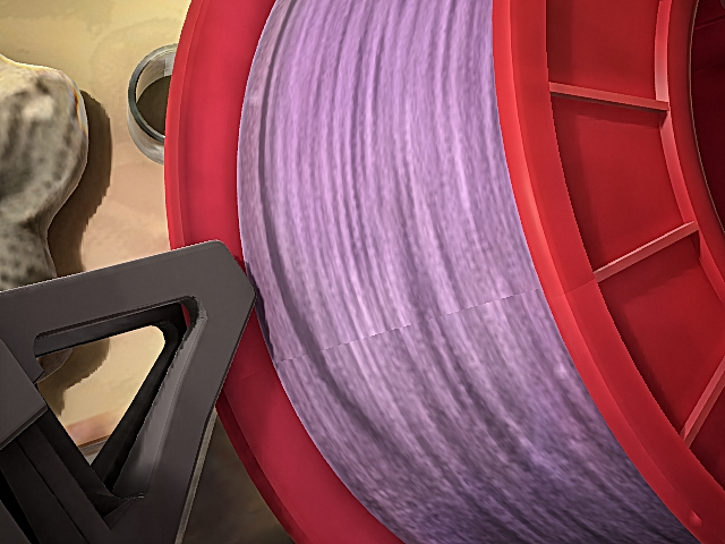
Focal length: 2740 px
How far is the small grey ring at 147,66 from me, looking through this camera, in cm? Roughly is fine. Return JSON.
=> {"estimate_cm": 83}
Range to the surface at 118,224, in cm? Roughly is fine. Return JSON.
=> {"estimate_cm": 84}
What depth does the camera see the surface at 586,313 at, in cm? Roughly is fine. Return JSON.
=> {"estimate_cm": 48}
